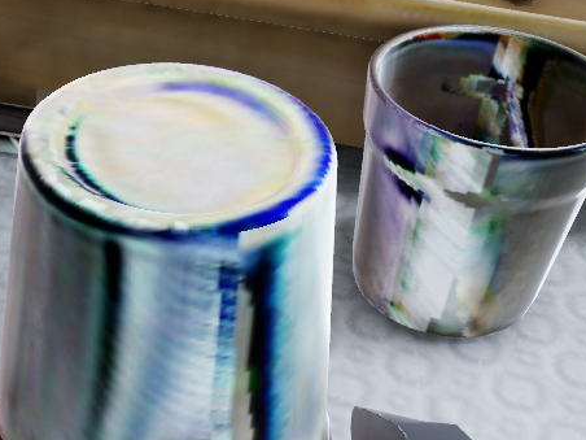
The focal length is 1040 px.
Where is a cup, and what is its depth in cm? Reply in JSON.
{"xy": [499, 188], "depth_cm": 27.3}
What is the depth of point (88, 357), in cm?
17.6
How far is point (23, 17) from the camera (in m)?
0.372
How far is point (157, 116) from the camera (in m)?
0.187
